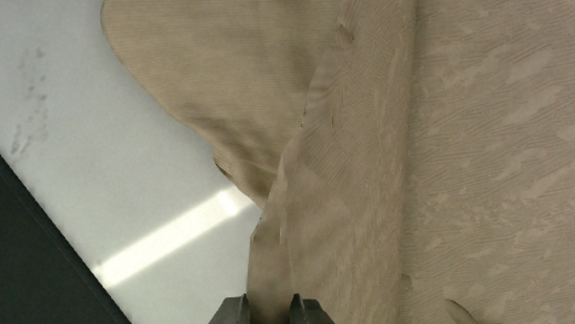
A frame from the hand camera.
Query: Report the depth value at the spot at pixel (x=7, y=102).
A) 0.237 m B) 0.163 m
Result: A
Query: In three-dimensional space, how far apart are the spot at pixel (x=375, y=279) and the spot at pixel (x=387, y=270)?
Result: 0.013 m
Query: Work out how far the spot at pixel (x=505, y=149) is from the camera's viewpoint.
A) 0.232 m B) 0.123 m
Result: A
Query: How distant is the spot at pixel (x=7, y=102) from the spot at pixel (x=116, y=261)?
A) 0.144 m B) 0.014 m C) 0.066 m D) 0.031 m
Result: C
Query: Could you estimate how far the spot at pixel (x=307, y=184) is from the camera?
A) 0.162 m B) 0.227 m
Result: A
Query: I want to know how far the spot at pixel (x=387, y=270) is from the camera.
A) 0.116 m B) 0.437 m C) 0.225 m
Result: C
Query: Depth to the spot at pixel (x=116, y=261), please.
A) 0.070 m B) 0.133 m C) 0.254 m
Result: C
